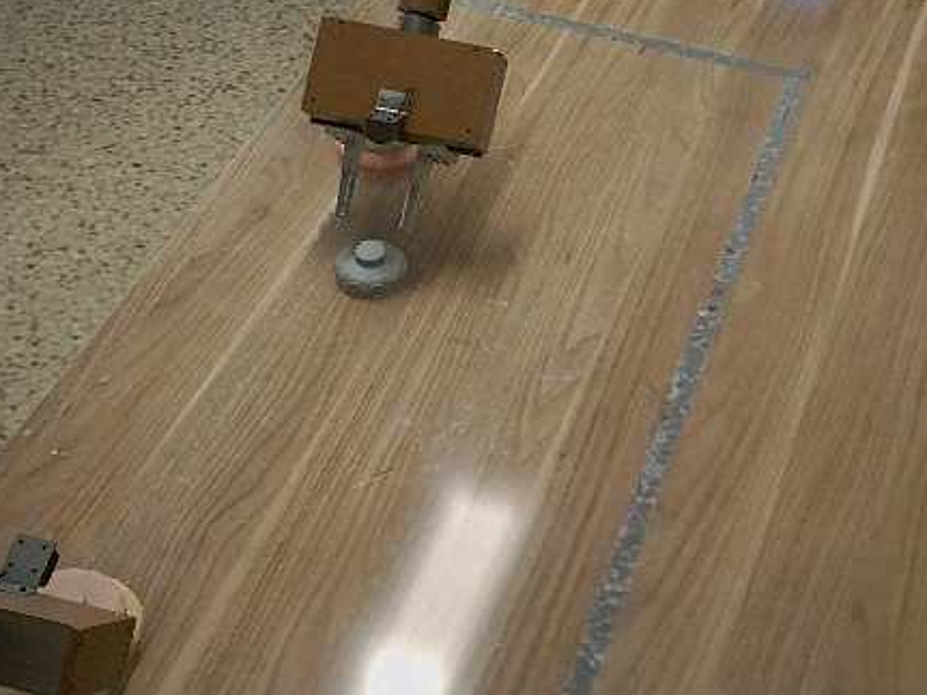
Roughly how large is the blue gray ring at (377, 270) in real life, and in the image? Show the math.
True size: about 6.1 cm
Edges: (333, 267), (406, 267)
Size in the image = 406 - 333 = 73 px
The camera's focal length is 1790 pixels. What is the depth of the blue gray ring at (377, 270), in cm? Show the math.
Distance = focal length * true size / size in the image = 1790 * 6.1 / 73 = 149.6 cm
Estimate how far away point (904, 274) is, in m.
1.58
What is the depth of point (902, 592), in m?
1.30
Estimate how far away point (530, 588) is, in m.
1.28
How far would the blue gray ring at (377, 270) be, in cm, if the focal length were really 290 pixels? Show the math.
Distance = focal length * true size / size in the image = 290 * 6.1 / 73 = 24.2 cm
